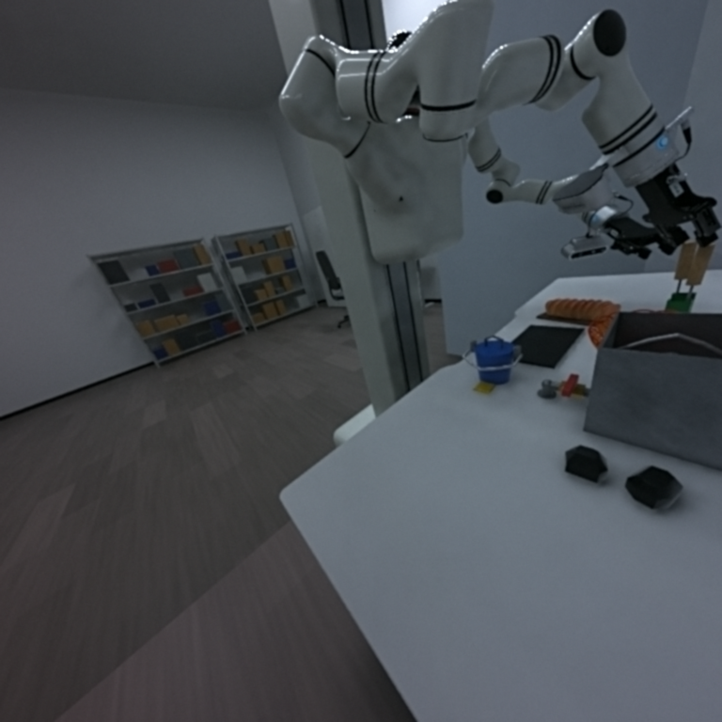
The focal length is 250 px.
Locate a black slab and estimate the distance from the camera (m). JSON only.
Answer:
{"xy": [542, 350], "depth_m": 0.512}

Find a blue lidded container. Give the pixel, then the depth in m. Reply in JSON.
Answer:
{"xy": [487, 349], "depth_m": 0.449}

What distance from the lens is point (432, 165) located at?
52.0cm

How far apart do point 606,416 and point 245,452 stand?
69.98 inches

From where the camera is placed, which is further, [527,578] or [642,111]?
[642,111]

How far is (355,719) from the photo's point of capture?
60.5 centimetres

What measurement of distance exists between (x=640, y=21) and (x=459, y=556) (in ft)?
6.011

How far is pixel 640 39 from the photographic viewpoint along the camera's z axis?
91.8 cm

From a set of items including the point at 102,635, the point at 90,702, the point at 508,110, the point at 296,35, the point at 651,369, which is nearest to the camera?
the point at 651,369

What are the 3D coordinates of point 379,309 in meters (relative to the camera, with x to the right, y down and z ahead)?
(0.055, -0.154, 0.743)

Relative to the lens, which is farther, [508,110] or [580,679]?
[508,110]

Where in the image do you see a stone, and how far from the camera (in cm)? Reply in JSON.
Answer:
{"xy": [663, 493], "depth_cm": 22.3}

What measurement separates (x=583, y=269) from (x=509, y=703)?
5.680 ft

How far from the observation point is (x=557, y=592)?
0.199m

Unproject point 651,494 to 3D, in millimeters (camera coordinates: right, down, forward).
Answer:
(267, 123, 227)

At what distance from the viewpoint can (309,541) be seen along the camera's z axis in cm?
28.0

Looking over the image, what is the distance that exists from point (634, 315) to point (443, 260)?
1.719 metres

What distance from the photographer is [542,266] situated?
1.434 metres

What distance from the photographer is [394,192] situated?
517 mm

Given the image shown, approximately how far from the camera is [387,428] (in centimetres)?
41.9
